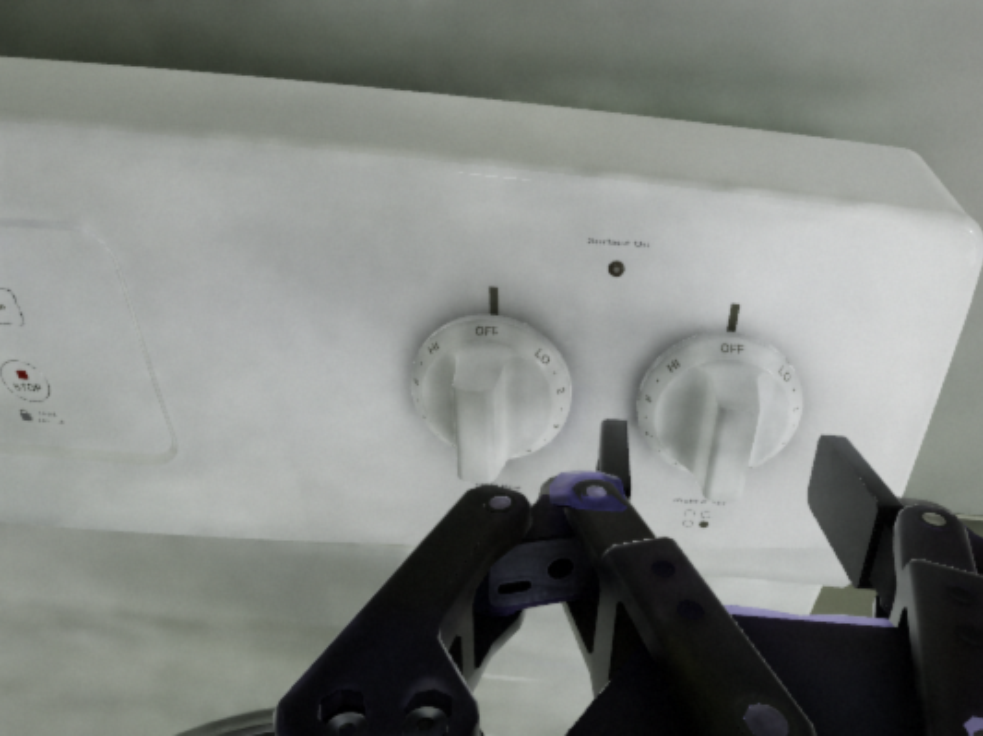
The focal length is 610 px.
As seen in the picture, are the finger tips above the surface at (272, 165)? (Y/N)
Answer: N
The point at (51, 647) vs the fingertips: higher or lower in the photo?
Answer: lower
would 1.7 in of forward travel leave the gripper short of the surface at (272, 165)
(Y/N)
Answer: N
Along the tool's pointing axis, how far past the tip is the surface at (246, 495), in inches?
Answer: about 1.8 in
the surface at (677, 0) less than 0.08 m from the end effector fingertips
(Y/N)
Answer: N
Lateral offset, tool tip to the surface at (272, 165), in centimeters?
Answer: left 12.7 cm
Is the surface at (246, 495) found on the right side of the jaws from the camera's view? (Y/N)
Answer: N
